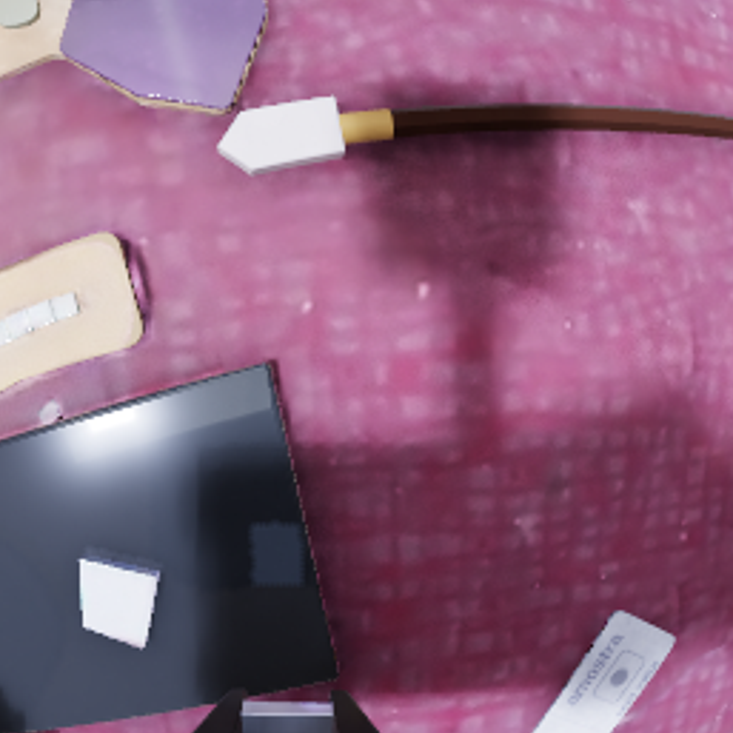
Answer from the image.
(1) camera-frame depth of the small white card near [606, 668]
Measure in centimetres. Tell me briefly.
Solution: 15.9 cm or so.
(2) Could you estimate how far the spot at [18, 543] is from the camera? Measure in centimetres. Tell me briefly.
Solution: 12.7 cm from the camera.
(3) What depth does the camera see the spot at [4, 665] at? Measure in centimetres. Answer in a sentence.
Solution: It's roughly 12.8 cm from the lens.
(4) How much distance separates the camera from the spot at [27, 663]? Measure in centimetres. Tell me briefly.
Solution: 12.9 cm or so.
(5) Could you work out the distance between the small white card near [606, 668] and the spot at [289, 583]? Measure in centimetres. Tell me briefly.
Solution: Around 9.9 cm, point to point.
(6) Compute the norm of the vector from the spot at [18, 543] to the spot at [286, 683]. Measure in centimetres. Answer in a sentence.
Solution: They're about 7.5 cm apart.
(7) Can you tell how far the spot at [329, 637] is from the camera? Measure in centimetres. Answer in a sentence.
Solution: Its depth is about 14.1 cm.
